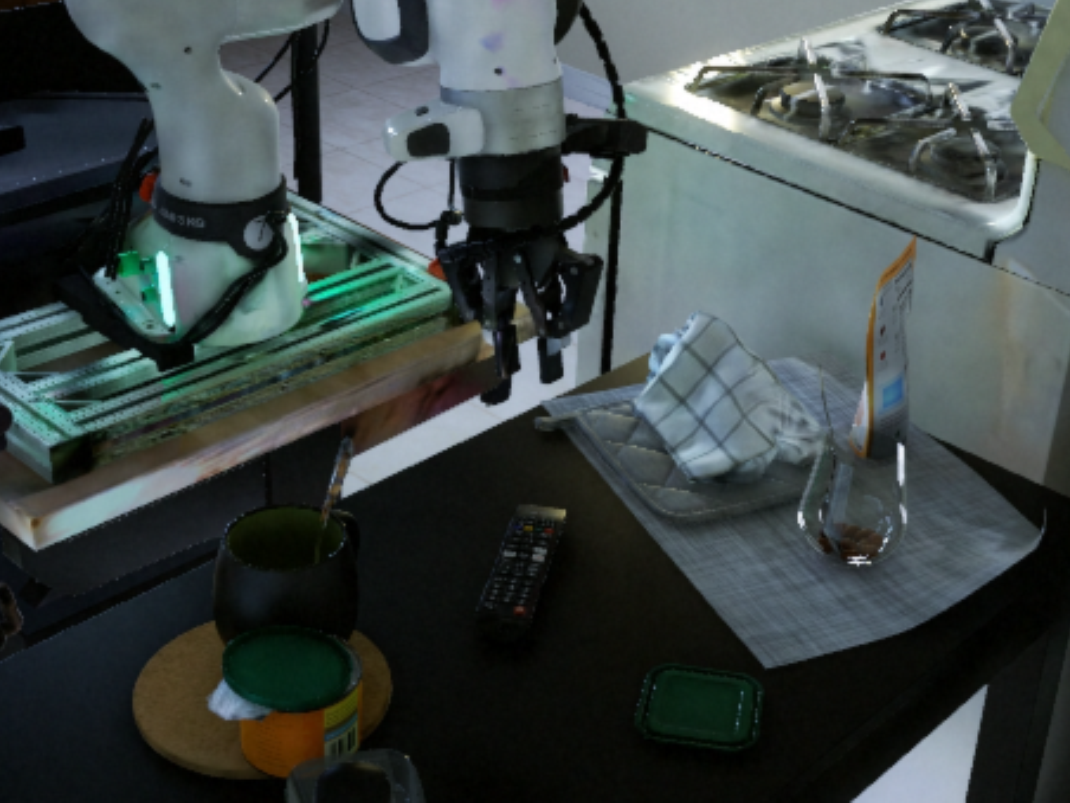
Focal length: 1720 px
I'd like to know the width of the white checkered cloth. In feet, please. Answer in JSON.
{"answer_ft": 0.4}

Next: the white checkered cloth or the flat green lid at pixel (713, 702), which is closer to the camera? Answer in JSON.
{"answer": "flat green lid"}

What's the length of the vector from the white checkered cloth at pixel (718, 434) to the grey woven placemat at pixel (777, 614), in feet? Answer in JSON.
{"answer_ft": 0.7}

